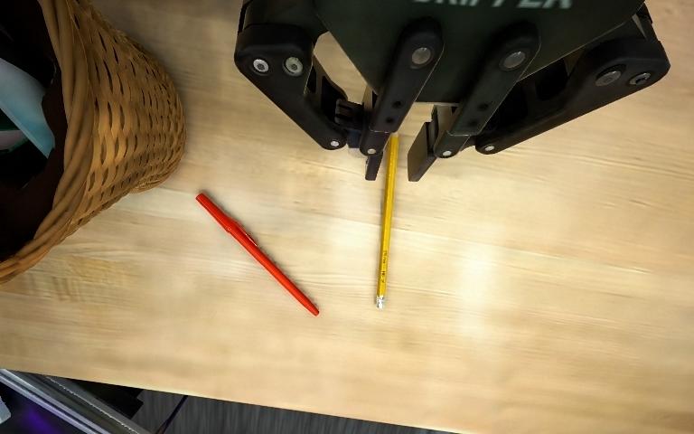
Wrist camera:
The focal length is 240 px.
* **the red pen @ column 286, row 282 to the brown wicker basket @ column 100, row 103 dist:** 17.2 centimeters
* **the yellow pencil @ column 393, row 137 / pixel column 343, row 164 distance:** 4.5 centimeters
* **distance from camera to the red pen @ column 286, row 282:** 22.6 centimeters
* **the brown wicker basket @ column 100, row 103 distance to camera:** 10.0 centimeters
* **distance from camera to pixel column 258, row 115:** 19.4 centimeters
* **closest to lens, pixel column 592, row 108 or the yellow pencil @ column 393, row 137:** pixel column 592, row 108
